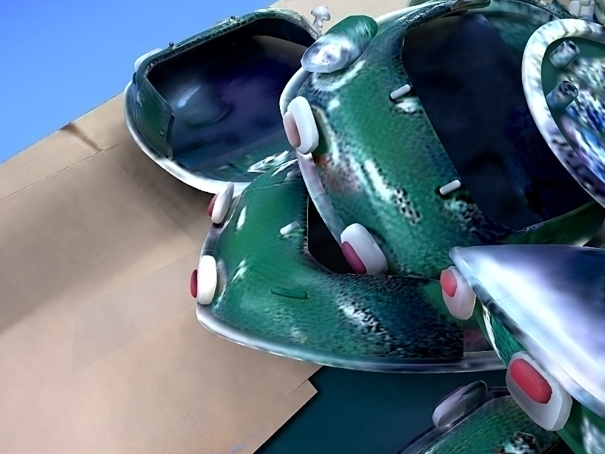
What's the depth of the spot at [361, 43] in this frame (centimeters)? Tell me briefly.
Looks like 34.4 centimeters.
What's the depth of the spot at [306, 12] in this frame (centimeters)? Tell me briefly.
Looks like 63.5 centimeters.
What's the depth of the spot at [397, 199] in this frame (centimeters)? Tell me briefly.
Looks like 32.9 centimeters.
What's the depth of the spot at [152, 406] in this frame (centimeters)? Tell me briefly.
Looks like 37.4 centimeters.
